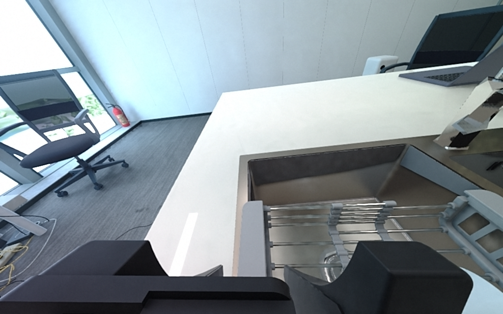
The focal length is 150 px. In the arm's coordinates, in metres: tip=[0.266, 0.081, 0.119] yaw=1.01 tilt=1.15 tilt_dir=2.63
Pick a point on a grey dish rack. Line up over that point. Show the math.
Grey dish rack: at (483, 203)
Going straight down, the gripper lands at: (259, 288)
Error right in the picture ≈ 0.337 m
Error up in the picture ≈ 0.093 m
Picture right, in the arm's axes = (cos(yaw), sin(yaw)) = (cos(1.01), sin(1.01)) = (0.532, 0.847)
Picture up, in the arm's axes = (-sin(yaw), cos(yaw)) = (-0.847, 0.532)
Move = error right * picture right + error up * picture up = 0.337 * (0.532, 0.847) + 0.093 * (-0.847, 0.532) = (0.101, 0.335) m
Goal = tip + move = (0.266, 0.081) + (0.101, 0.335) = (0.367, 0.416) m
Distance to move = sqrt(0.101^2 + 0.335^2) = 0.350 m
Lined up before the move (within 0.02 m)? 0.350 >= 0.02, so no
